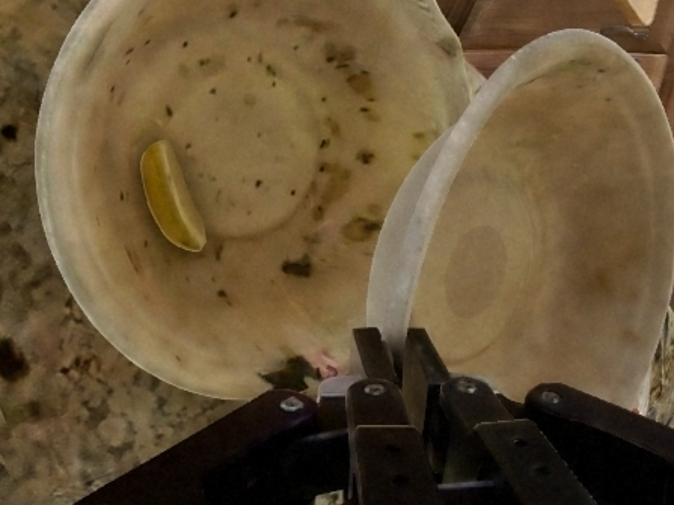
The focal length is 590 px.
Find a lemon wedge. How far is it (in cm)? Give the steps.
Position in the image: (184, 232)
Edges: (147, 147), (191, 251)
Apparent span = √((191 − 147)² + (251 − 147)²) = 113 px
True span ≈ 5.2 cm
Depth = focal length × true span / apparent span = 590 × 5.2 / 113 = 27.2 cm
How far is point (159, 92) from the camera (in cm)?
25.6
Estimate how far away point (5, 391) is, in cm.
25.8
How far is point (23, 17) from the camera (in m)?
0.220
